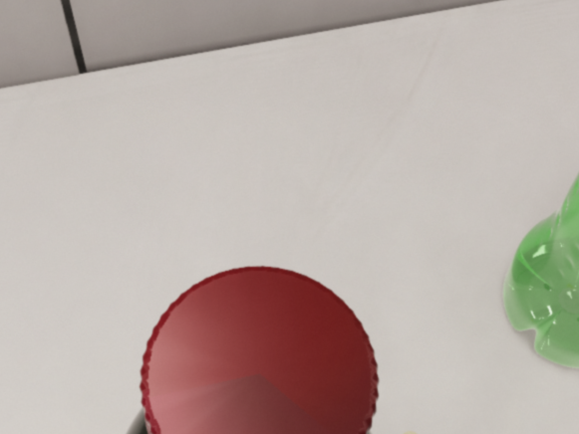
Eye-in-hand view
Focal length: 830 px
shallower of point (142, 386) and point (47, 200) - Point (142, 386)
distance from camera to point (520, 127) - 40 centimetres
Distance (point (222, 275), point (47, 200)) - 29 centimetres
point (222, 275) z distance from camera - 11 centimetres
